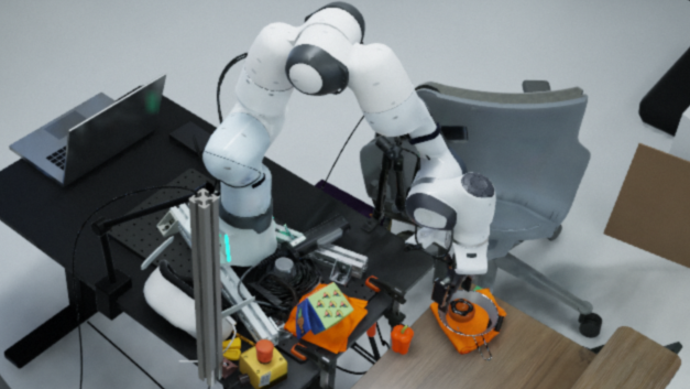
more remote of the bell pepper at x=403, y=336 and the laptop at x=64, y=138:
The laptop
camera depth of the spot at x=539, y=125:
9 ft
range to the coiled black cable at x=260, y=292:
8 ft
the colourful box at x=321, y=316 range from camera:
8 ft
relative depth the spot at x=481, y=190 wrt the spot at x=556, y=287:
-4 ft
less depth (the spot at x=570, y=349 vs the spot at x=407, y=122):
The spot at x=407, y=122
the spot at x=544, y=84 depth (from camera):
11 ft
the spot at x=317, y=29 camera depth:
7 ft
